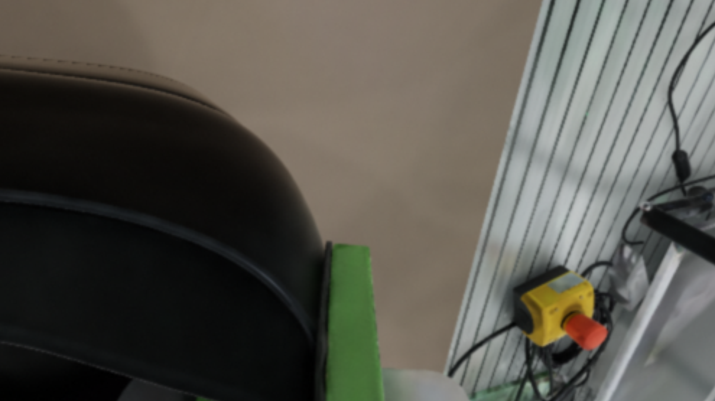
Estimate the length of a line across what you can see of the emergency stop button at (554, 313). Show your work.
Physical span ≈ 10.3 cm
Edges: (517, 326), (593, 301)
Span in the image = √((593 − 517)² + (326 − 301)²) = 80 px
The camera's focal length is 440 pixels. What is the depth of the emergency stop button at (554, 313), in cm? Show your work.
Distance from the camera = focal length × physical span ÷ span in the image = 440 × 10.3 ÷ 80 = 56.6 cm
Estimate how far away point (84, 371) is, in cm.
9.9
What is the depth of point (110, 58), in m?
0.167
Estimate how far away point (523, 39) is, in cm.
22.7
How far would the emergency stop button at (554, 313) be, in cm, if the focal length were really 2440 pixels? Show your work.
Distance from the camera = focal length × physical span ÷ span in the image = 2440 × 10.3 ÷ 80 = 314.1 cm
